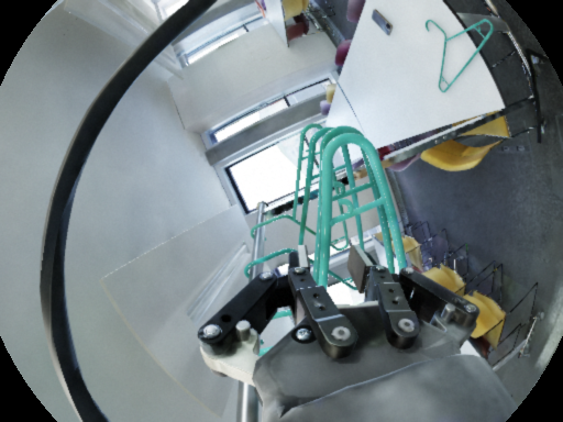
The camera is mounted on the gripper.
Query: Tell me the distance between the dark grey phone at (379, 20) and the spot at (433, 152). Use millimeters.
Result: Estimated: 768 millimetres.
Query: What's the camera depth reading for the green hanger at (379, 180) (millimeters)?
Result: The depth is 155 millimetres.
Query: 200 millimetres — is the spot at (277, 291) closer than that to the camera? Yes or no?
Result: Yes.
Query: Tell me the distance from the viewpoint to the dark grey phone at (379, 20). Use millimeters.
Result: 649 millimetres, roughly.
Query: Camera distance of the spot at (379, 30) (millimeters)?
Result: Roughly 717 millimetres from the viewpoint.
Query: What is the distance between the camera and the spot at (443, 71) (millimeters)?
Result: About 526 millimetres from the camera.
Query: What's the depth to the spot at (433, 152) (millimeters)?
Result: It's roughly 955 millimetres from the lens.
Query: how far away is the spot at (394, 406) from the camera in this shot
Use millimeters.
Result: It's 23 millimetres away.
